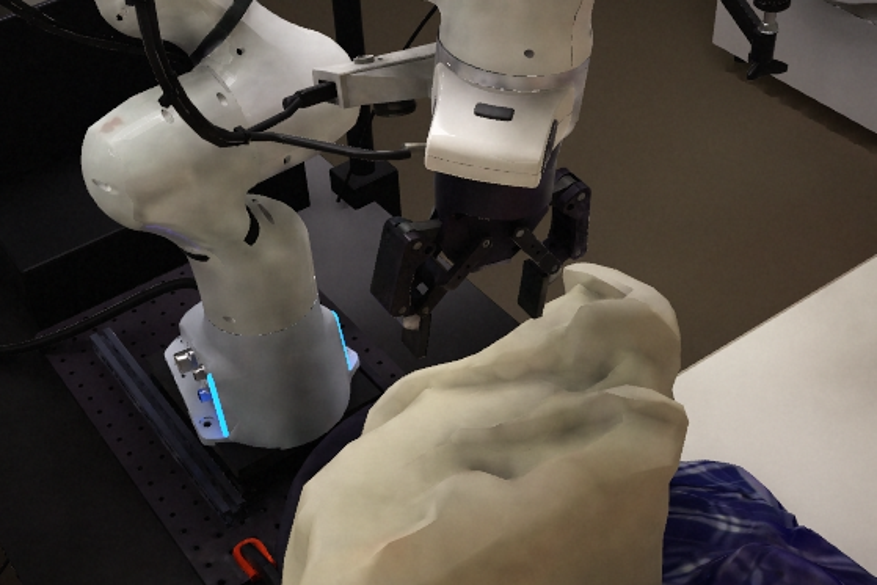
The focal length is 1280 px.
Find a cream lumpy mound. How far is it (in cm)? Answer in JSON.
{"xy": [578, 471], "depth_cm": 81.3}
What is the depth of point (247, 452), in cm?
125.8
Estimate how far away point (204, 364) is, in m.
1.246
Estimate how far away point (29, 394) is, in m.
1.421
